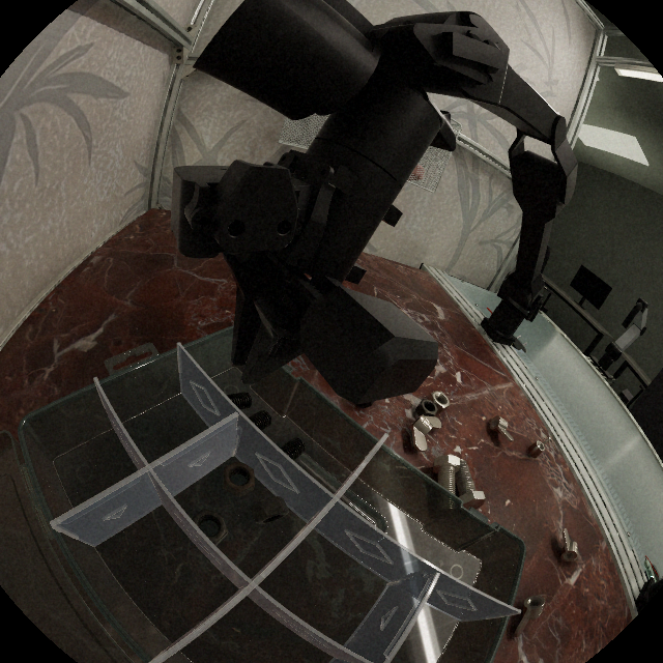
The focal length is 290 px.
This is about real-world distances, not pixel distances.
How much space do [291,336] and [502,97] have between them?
0.216m

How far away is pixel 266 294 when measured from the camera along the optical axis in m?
0.185

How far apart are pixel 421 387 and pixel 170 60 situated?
0.741 meters

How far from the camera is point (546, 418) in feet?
1.218

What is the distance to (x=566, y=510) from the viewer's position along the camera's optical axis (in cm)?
21.9

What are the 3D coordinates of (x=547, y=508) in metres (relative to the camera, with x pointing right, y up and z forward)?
(0.247, -0.202, 0.219)

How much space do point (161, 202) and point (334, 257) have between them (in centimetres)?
62.8

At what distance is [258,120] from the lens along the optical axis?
1.591ft

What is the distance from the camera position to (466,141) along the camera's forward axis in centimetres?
53.2

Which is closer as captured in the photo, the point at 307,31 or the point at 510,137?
the point at 307,31

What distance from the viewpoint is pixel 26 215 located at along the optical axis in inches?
6.89

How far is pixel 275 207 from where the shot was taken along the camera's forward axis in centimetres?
9.0

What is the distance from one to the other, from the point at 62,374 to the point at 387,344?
26.3cm

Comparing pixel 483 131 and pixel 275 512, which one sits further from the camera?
pixel 483 131

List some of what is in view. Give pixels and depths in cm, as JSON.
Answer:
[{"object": "silver bolt", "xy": [444, 465], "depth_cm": 21.7}]

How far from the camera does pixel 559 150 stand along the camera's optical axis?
19.2 centimetres

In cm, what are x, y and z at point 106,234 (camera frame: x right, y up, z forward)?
(-41.1, 17.7, 39.1)
